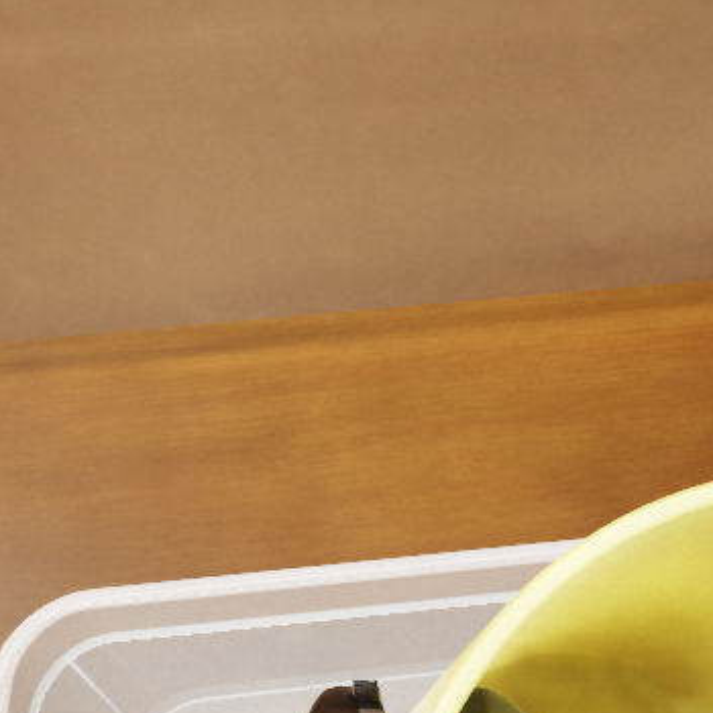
Report the depth value at point column 280, row 328. Measure in millimetres. 414 mm.
Which lies at the greater depth: point column 141, row 351 or point column 328, row 51? Point column 141, row 351.
What is the depth value of point column 74, row 424? Measure in millimetres. 396 mm.
Depth to point column 121, row 369, please. Measure in millimetres. 408 mm.
Please compute the straight-line distance between point column 74, row 424 and point column 121, row 369. Measure in millimetres. 26 mm.
